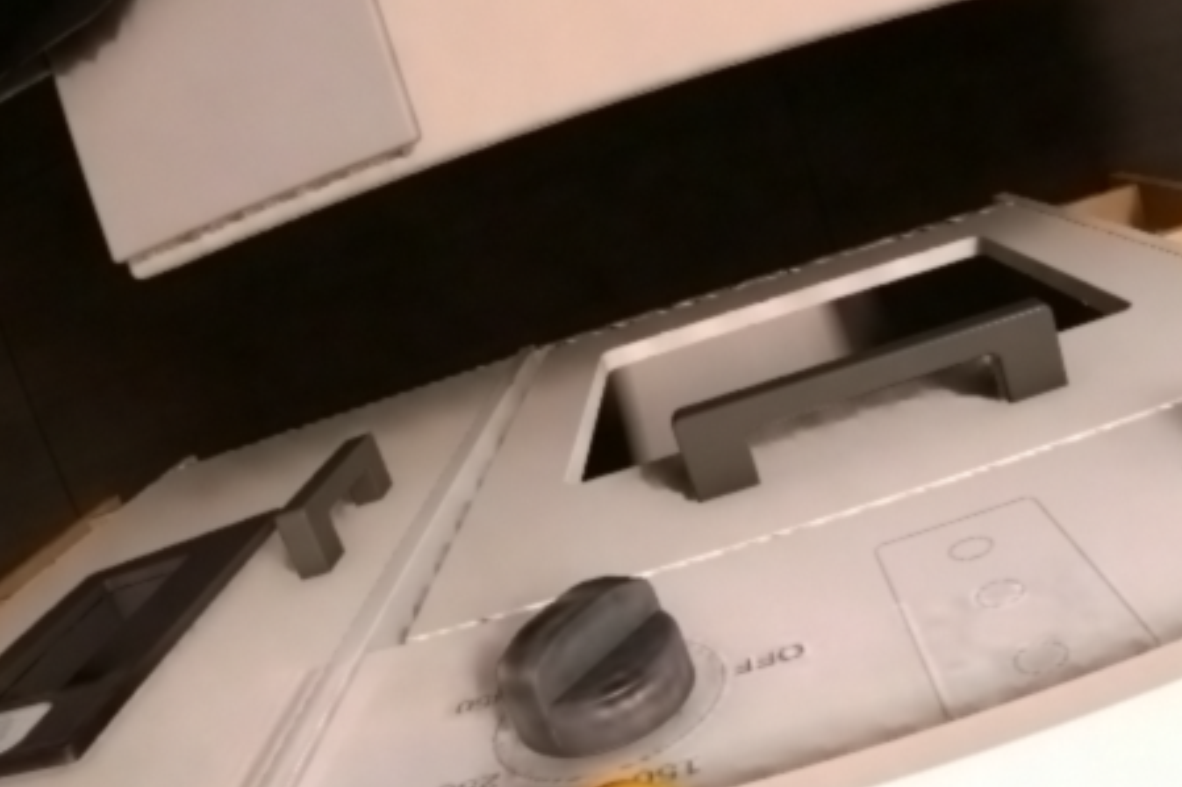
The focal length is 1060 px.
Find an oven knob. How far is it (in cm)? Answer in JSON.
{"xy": [556, 672], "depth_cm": 20.1}
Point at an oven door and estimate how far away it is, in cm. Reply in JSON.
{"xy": [659, 438], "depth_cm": 43.1}
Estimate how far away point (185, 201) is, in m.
0.241
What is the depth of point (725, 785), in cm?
17.9
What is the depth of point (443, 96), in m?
0.243
